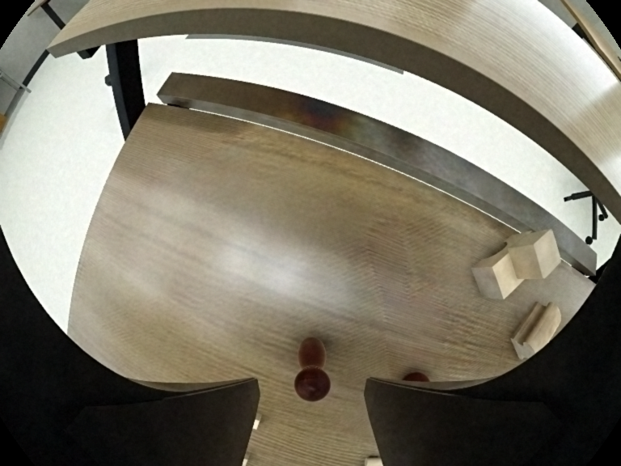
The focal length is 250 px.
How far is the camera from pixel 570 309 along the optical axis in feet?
0.55

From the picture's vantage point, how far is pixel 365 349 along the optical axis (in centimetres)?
16.8

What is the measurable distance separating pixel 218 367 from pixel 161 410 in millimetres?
162

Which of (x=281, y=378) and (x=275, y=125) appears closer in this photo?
(x=281, y=378)

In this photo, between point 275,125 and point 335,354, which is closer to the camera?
point 335,354

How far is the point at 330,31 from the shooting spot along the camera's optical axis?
62mm

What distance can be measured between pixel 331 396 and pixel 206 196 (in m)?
0.18

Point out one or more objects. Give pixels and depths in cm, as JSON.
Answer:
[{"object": "light wooden arch block", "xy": [501, 274], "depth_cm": 14.7}]

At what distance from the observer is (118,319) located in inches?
6.65

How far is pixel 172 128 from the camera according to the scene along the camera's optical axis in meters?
0.20

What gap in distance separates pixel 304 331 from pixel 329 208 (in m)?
0.09

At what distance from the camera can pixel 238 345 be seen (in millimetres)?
168

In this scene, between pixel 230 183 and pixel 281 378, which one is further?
pixel 230 183

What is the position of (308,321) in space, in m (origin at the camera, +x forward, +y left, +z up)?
(0.171, 0.001, -0.064)

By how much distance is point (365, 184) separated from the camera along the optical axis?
0.19 metres

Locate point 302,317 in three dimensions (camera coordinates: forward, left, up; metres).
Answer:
(0.172, 0.006, -0.061)

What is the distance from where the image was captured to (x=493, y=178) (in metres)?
0.19

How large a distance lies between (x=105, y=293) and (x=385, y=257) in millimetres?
251
